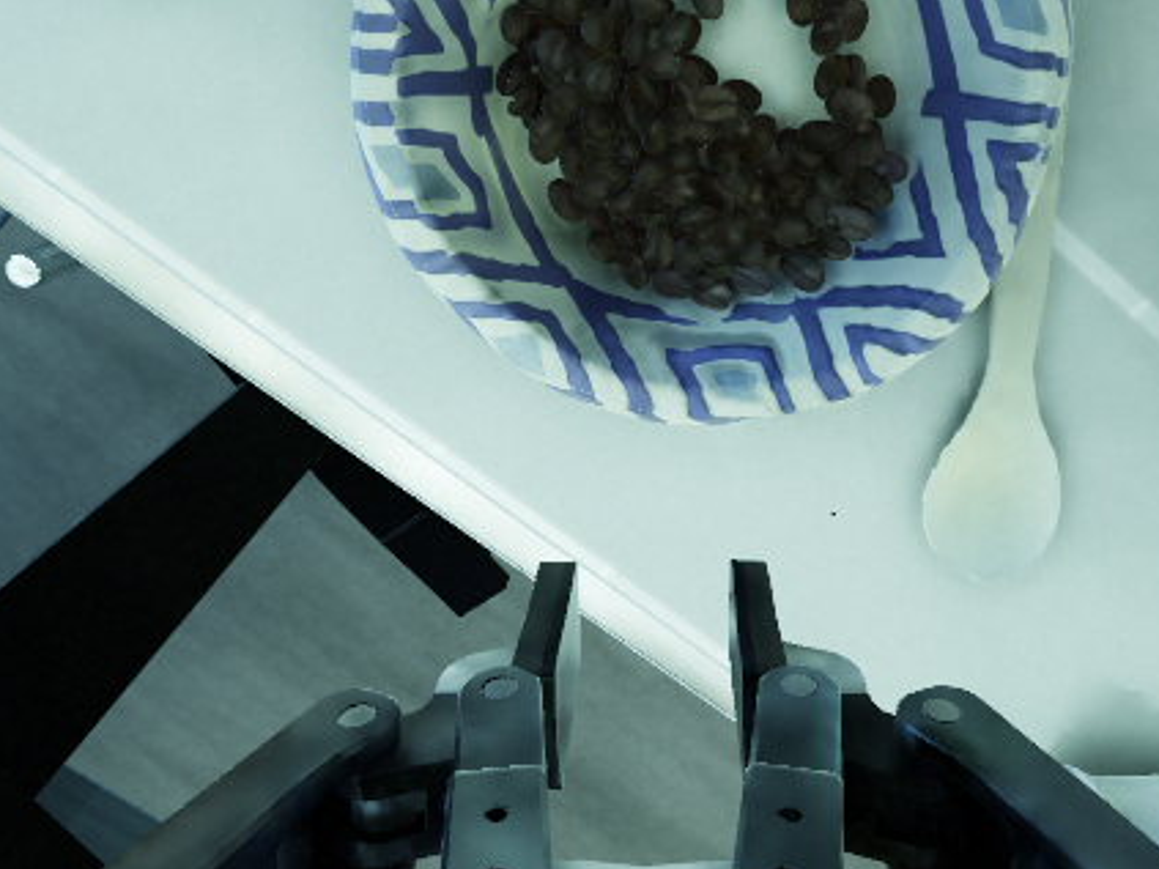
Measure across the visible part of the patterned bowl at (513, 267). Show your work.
Physical size: about 15.0 cm
Opposite edges: (354, 101), (1065, 101)
Size in the image = 1065 - 354 = 711 px
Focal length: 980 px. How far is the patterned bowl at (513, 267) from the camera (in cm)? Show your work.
Depth = focal length * physical size / size in the image = 980 * 15.0 / 711 = 20.7 cm
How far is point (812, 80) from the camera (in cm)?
24.0
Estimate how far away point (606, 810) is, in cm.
136.5
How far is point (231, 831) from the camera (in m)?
0.115
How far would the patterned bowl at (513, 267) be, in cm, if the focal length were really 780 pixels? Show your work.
Depth = focal length * physical size / size in the image = 780 * 15.0 / 711 = 16.5 cm
